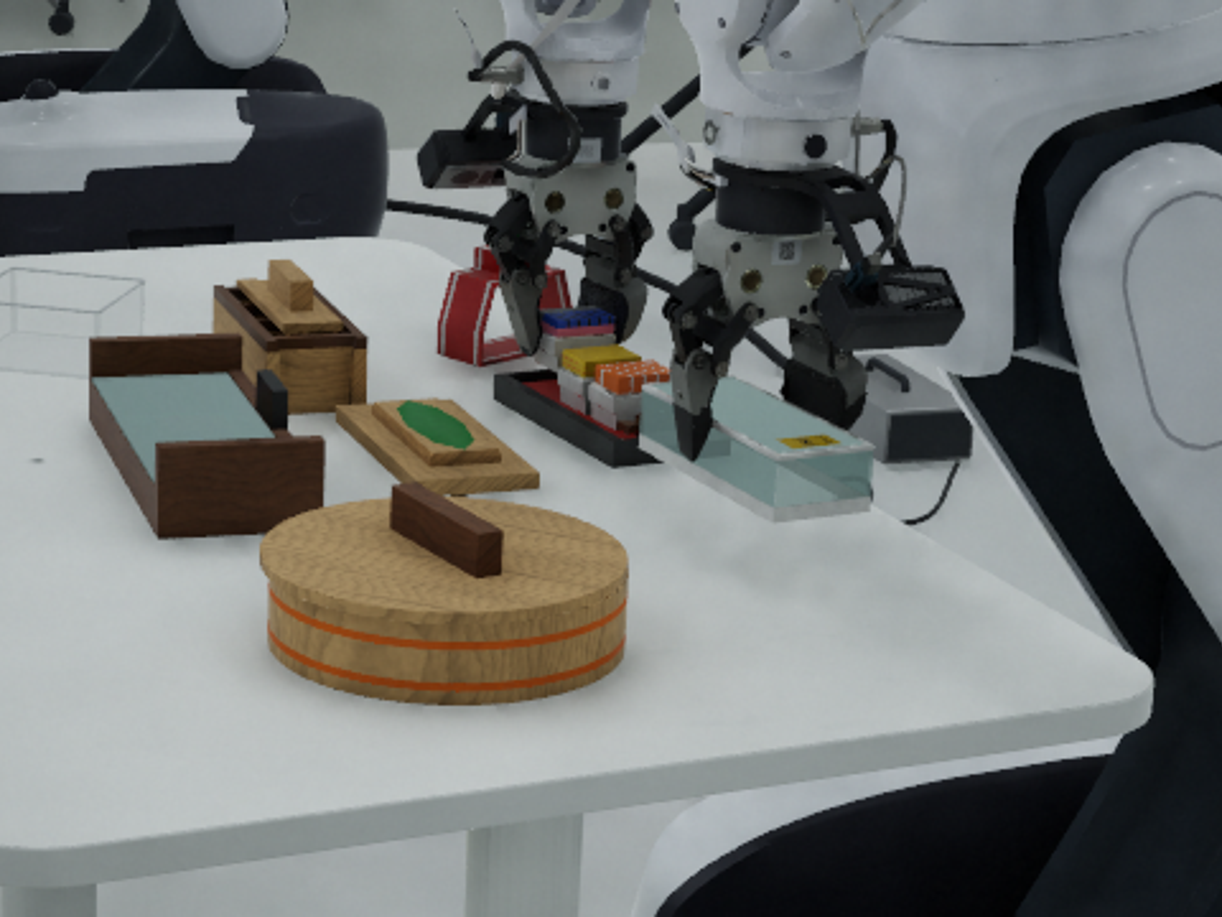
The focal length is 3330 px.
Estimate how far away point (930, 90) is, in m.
1.90
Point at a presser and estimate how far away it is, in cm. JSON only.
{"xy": [291, 289], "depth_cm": 198.9}
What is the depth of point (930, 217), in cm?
192.2
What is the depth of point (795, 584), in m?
1.72
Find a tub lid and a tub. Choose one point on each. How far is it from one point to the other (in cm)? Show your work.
Tub lid: pixel (535, 559), depth ≈ 159.0 cm
Tub: pixel (296, 640), depth ≈ 155.1 cm
Difference in the image plane ≈ 11.6 cm
Depth difference = 159.0 − 155.1 = 3.9 cm
Total distance = √(difference in the image plane² + depth difference²) = √(11.6² + 3.9²) = 12.2 cm
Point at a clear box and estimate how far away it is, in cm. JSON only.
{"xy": [54, 340], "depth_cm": 201.4}
